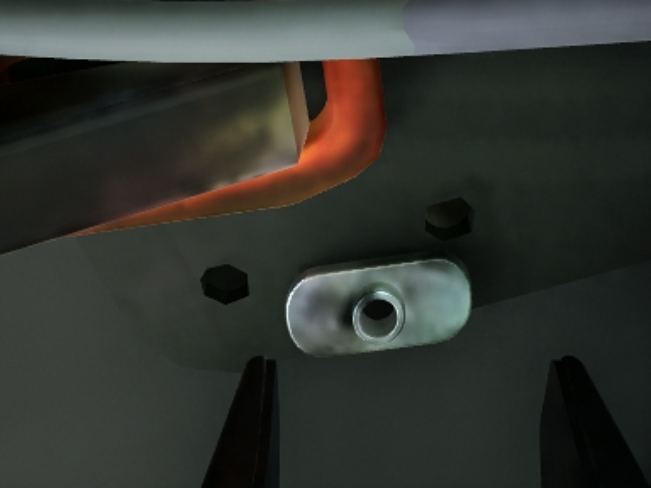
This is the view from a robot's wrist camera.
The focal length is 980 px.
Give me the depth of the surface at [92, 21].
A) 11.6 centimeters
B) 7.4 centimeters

B)

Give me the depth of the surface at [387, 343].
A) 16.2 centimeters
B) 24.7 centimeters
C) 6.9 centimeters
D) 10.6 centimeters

D)

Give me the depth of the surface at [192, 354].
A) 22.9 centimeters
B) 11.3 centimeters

B)

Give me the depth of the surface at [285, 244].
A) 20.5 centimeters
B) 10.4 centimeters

B)

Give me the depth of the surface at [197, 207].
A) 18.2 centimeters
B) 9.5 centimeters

B)

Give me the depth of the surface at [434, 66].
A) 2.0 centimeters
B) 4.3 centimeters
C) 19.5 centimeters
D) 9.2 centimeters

D)

